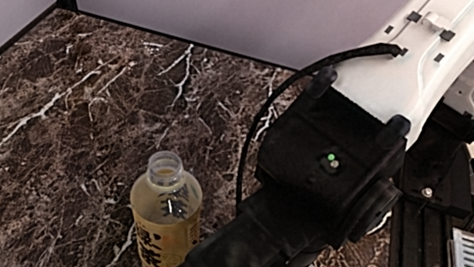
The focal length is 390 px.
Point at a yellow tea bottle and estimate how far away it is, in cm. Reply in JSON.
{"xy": [176, 227], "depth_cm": 32.8}
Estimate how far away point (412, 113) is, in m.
0.211
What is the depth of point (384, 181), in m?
0.223
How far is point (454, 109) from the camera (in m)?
0.487
